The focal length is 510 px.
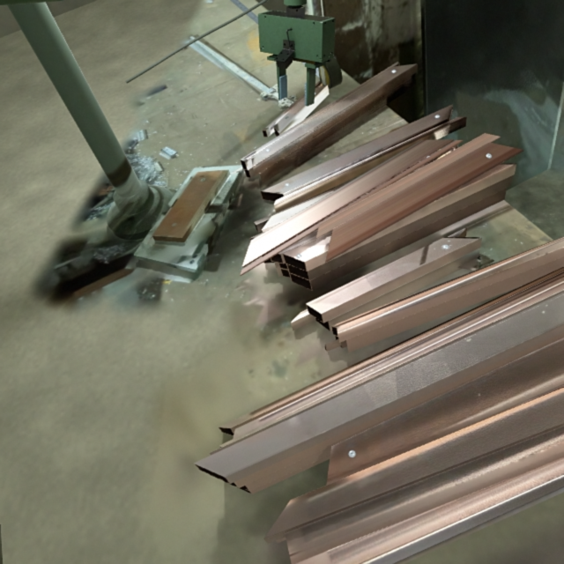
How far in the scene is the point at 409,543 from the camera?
1.631 ft

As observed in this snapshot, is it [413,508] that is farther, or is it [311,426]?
[311,426]

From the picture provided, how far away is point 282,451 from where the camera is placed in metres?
0.577

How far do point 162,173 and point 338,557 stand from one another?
83.0cm

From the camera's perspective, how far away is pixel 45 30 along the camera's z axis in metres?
0.721

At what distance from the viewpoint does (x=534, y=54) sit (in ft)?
4.922

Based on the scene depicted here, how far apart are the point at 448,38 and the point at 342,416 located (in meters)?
1.157

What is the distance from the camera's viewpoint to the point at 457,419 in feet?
1.962

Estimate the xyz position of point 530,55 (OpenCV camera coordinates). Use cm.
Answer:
(73.1, -66.4, 149.9)

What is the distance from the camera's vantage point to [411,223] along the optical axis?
2.629ft

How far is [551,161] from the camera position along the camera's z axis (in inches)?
72.85

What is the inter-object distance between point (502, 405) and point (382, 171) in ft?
1.340

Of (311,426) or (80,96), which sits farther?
(80,96)

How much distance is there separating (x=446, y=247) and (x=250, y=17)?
1082 mm

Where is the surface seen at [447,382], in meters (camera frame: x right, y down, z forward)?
(0.196, 0.120, 0.607)

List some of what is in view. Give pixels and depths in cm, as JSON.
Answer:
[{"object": "long copper profile", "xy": [276, 149], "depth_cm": 98.7}, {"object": "metal profile", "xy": [368, 380], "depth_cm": 61.0}]

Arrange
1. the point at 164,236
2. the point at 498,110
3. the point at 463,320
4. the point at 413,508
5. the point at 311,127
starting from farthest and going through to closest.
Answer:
1. the point at 498,110
2. the point at 311,127
3. the point at 164,236
4. the point at 463,320
5. the point at 413,508

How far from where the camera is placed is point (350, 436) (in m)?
0.617
